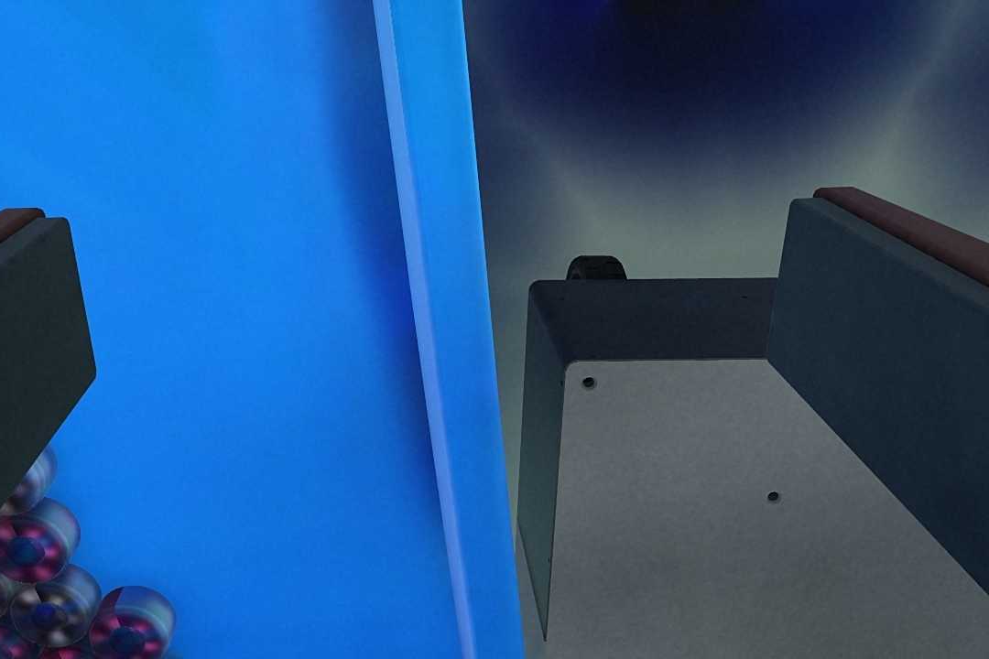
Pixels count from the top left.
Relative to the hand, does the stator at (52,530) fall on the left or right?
left
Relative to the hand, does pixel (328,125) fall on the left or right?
left
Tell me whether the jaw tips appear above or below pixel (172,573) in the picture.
above
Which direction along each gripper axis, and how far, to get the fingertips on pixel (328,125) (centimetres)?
left by 2.8 cm, down by 1.9 cm, forward by 20.4 cm
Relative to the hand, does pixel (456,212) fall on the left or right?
right
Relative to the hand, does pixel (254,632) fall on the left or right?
left
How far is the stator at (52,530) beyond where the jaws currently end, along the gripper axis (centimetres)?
18.6 cm
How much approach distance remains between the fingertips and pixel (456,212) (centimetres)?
12.3 cm
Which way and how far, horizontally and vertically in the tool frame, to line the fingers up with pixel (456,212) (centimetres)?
right by 1.3 cm, down by 2.9 cm
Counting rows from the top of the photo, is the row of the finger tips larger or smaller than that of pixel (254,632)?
smaller
